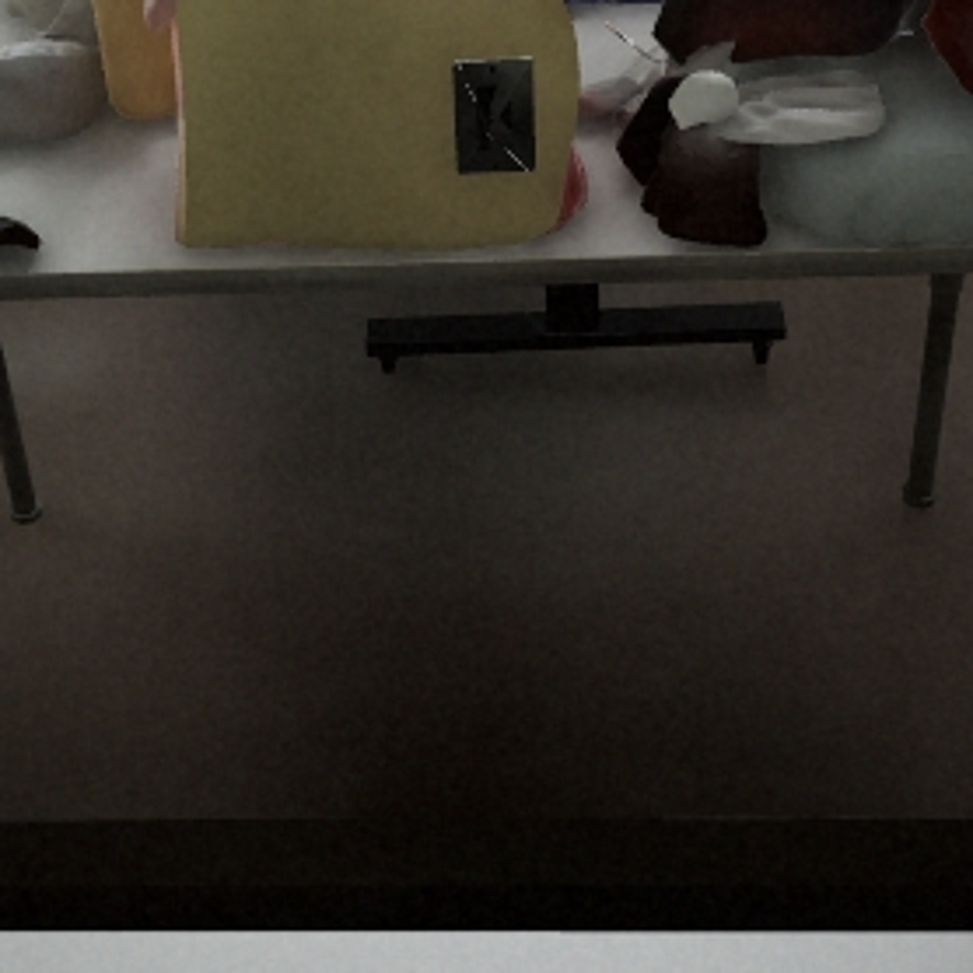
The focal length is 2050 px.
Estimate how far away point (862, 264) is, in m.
1.86
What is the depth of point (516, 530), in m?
2.94
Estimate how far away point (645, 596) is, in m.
2.82
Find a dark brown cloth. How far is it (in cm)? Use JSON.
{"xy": [705, 173], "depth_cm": 184.0}
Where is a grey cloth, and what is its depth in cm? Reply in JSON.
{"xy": [61, 96], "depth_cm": 208.8}
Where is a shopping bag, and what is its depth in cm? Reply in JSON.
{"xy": [316, 120], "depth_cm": 184.9}
